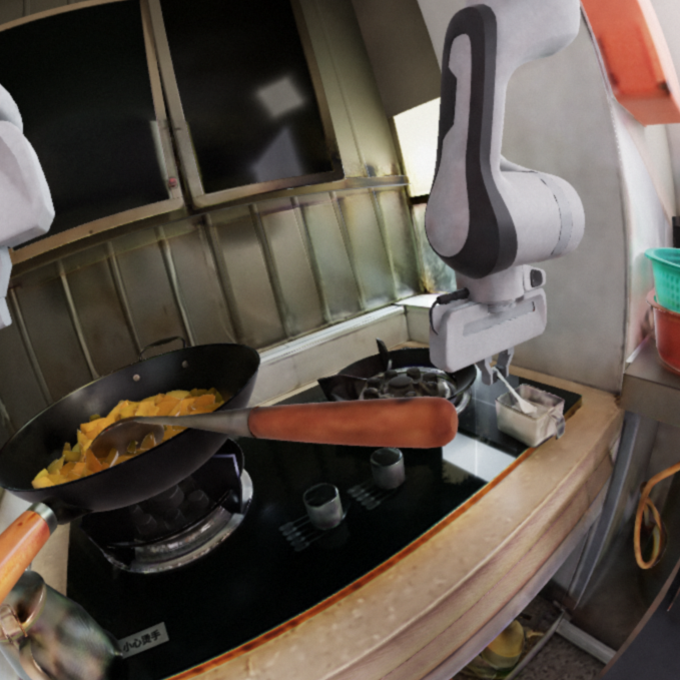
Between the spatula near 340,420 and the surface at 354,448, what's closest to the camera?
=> The spatula near 340,420
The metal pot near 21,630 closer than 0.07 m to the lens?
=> Nope
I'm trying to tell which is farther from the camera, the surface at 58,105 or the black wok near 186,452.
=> The surface at 58,105
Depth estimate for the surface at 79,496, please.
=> 0.233 m
